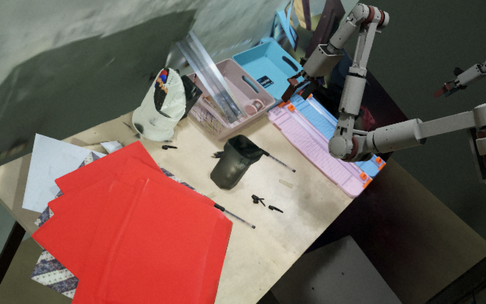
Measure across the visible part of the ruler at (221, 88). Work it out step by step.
Physical size ≈ 30.5 cm
Opposite edges: (187, 38), (241, 117)
Size in pixels = sqrt((241 - 187)^2 + (117 - 38)^2) = 96 px
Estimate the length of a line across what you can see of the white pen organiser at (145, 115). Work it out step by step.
Physical size ≈ 19.0 cm
Opposite edges: (144, 136), (181, 79)
Size in pixels = sqrt((181 - 144)^2 + (136 - 79)^2) = 68 px
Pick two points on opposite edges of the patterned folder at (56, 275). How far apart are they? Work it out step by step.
Physical size ≈ 5.4 cm
Opposite edges: (50, 288), (62, 265)
Size in pixels = sqrt((62 - 50)^2 + (288 - 265)^2) = 26 px
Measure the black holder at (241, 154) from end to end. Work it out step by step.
Physical size ≈ 15.6 cm
Opposite edges: (213, 182), (251, 141)
Size in pixels = sqrt((251 - 213)^2 + (182 - 141)^2) = 56 px
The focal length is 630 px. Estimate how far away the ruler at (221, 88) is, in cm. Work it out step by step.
Distance from the camera = focal length * physical size / size in pixels = 630 * 30.5 / 96 = 200.2 cm
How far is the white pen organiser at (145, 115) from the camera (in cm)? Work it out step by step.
Distance from the camera = focal length * physical size / size in pixels = 630 * 19.0 / 68 = 176.0 cm
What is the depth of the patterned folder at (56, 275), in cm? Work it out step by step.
Distance from the camera = focal length * physical size / size in pixels = 630 * 5.4 / 26 = 130.8 cm
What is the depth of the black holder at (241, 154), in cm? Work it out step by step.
Distance from the camera = focal length * physical size / size in pixels = 630 * 15.6 / 56 = 175.5 cm
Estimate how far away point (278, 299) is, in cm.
212.8
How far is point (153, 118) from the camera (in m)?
1.692
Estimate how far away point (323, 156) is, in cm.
209.1
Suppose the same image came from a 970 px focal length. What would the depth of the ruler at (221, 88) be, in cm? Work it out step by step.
Distance from the camera = focal length * physical size / size in pixels = 970 * 30.5 / 96 = 308.2 cm
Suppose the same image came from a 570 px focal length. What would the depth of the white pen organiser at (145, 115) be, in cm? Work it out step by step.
Distance from the camera = focal length * physical size / size in pixels = 570 * 19.0 / 68 = 159.3 cm
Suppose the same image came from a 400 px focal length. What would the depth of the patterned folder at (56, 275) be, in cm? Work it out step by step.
Distance from the camera = focal length * physical size / size in pixels = 400 * 5.4 / 26 = 83.1 cm
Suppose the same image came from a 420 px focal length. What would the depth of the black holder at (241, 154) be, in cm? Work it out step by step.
Distance from the camera = focal length * physical size / size in pixels = 420 * 15.6 / 56 = 117.0 cm
